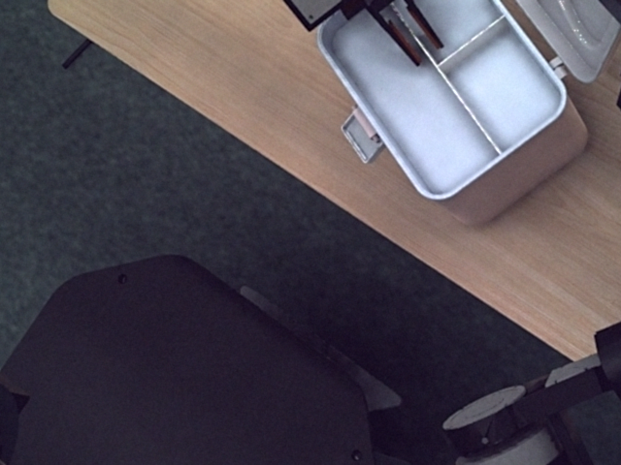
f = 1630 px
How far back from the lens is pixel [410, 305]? about 2.21 m
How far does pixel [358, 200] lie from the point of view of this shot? about 1.60 m
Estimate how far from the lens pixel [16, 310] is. about 2.43 m
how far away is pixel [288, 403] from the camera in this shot about 1.91 m
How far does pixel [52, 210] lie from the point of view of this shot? about 2.44 m
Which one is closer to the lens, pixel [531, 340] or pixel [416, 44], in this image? pixel [416, 44]
